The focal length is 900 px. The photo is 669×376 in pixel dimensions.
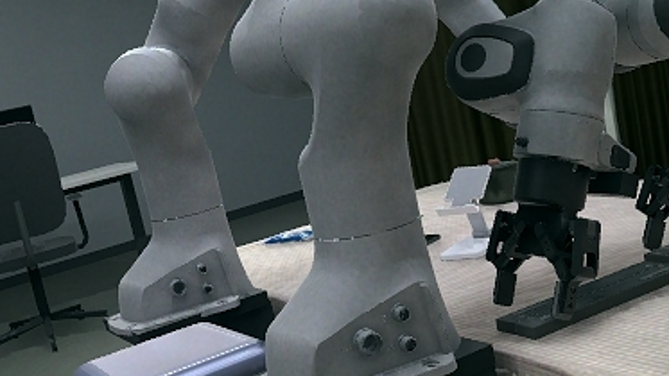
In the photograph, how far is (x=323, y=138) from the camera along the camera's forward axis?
2.787 ft

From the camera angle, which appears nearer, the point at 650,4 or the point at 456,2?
the point at 650,4

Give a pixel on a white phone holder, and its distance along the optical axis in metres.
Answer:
(474,188), 1.359 metres

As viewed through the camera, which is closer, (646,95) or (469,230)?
(469,230)

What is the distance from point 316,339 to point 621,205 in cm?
80.1

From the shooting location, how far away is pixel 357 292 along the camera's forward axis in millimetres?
853

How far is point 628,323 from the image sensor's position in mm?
925

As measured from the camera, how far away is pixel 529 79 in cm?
95.9

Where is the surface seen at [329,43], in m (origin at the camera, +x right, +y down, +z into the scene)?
(-0.005, -0.129, 0.806)

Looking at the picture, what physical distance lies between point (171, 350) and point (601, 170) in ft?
1.751

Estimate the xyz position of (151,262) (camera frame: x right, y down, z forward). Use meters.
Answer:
(-0.263, 0.107, 1.286)

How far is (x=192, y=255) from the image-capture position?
1288 mm

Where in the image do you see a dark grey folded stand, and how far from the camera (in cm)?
(538, 316), 95.4 cm

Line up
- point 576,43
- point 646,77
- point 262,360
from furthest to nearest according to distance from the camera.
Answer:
point 646,77 > point 262,360 > point 576,43

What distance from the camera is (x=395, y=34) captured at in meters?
0.783

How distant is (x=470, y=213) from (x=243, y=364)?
0.512 meters

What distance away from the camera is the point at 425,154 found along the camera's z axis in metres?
2.310

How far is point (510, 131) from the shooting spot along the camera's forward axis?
2287mm

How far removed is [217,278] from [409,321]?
499 millimetres
